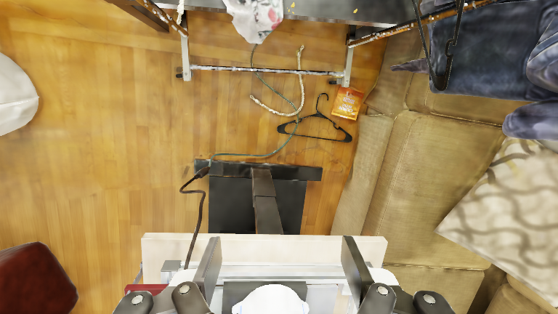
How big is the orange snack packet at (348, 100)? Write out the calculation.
Real span ≈ 14.2 cm
Opposite edges: (343, 116), (352, 89)
Span in pixels = √((352 - 343)² + (116 - 89)²) = 28 px
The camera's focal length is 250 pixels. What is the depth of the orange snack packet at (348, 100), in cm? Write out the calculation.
Depth = focal length × real span / span in pixels = 250 × 14.2 / 28 = 126.8 cm
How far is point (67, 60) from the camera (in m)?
1.06
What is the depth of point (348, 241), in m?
0.15
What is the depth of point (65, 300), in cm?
127.0
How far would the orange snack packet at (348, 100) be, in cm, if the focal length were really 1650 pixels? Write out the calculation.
Depth = focal length × real span / span in pixels = 1650 × 14.2 / 28 = 836.8 cm
